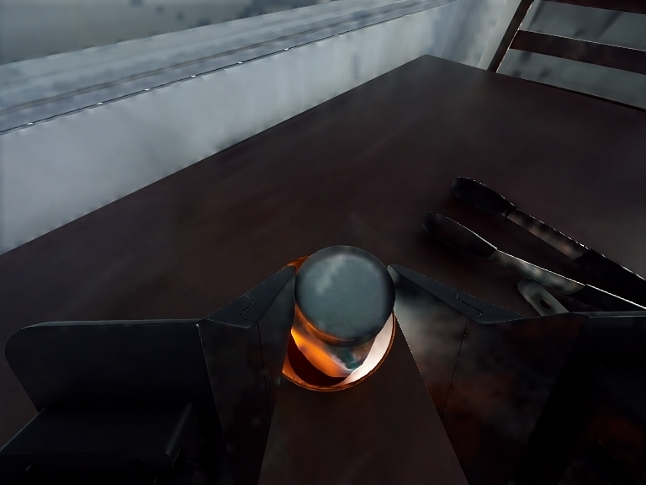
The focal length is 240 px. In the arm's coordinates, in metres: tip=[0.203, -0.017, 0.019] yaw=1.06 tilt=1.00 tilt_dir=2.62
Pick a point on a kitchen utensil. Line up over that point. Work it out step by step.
Kitchen utensil: at (543, 307)
Where the gripper would land: (336, 279)
Error right in the picture ≈ 0.202 m
Error up in the picture ≈ 0.026 m (measured in the arm's xy plane; from this camera angle, the point appears below the landing spot)
Picture right, in the arm's axes = (cos(yaw), sin(yaw)) = (cos(1.06), sin(1.06)) = (0.489, 0.872)
Picture up, in the arm's axes = (-sin(yaw), cos(yaw)) = (-0.872, 0.489)
Move = error right · picture right + error up · picture up = 0.202 · (0.489, 0.872) + 0.026 · (-0.872, 0.489) = (0.076, 0.189) m
Goal = tip + move = (0.203, -0.017) + (0.076, 0.189) = (0.279, 0.172) m
Length of the move = √(0.076² + 0.189²) = 0.204 m
Lined up before the move (within 0.02 m)? 0.204 ≥ 0.02, so no
